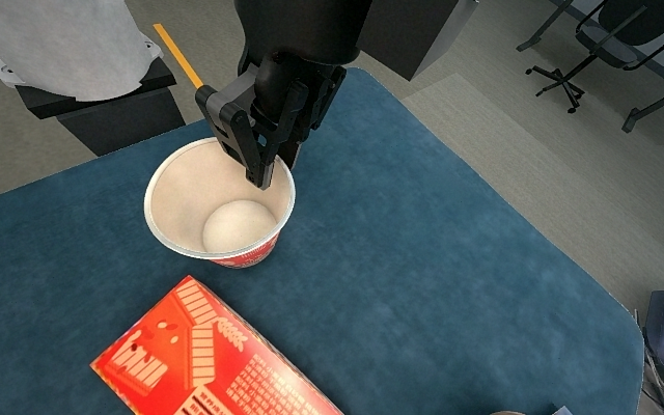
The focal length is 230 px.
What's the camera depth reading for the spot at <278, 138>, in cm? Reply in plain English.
Looks like 16.2 cm.
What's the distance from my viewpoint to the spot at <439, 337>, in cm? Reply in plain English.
I'd estimate 28.5 cm.
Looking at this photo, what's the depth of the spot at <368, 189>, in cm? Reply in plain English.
Close to 35.9 cm.
